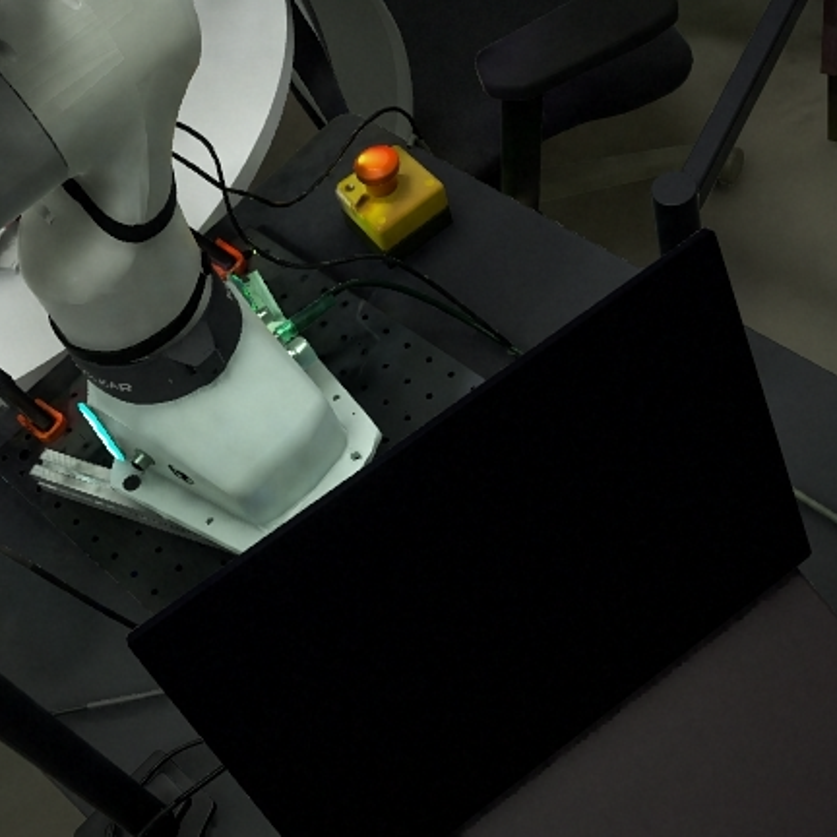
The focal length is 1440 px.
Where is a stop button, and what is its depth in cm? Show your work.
Pixel: (390, 204)
Edges: (358, 236), (425, 168)
Apparent size = √((425 - 358)² + (236 - 168)²) = 95 px
Physical size ≈ 8.4 cm
Depth = focal length × physical size / apparent size = 1440 × 8.4 / 95 = 127.3 cm
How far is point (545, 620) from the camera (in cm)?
78.9
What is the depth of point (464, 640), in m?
0.77
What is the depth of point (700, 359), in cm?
75.9
